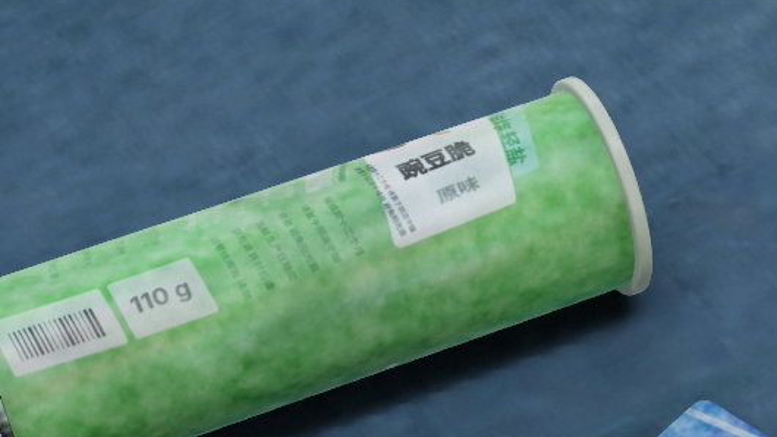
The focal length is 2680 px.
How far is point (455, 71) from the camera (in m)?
0.93
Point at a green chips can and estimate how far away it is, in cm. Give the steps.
Position in the image: (452, 225)
Edges: (264, 189), (335, 387)
Size in pixels = sqrt((335 - 264)**2 + (387 - 189)**2) = 210 px
True size ~ 6.3 cm
Depth = focal length * true size / size in pixels = 2680 * 6.3 / 210 = 80.4 cm
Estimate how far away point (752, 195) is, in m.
0.88
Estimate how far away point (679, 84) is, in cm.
91.8
